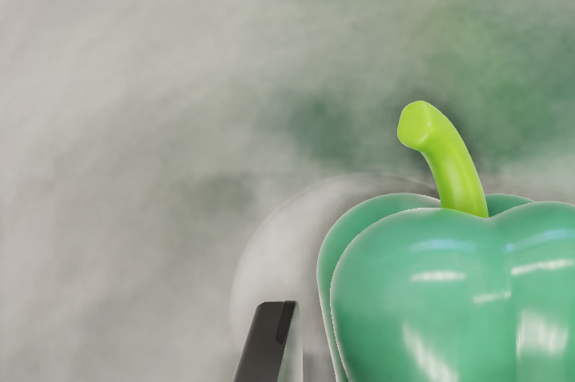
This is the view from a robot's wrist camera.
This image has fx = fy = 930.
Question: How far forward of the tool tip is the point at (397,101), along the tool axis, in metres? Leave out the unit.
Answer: 0.021

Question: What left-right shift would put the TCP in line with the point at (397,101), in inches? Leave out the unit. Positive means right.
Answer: -0.4

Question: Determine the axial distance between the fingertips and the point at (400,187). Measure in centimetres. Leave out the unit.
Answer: 2.3

